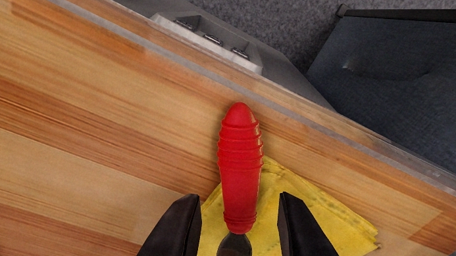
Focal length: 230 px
pixel (192, 85) left/right of gripper = left
pixel (192, 85) offset above or below gripper aim (wrist camera) = 2 inches up
finger-to-pixel (274, 174) gap = 1 inch
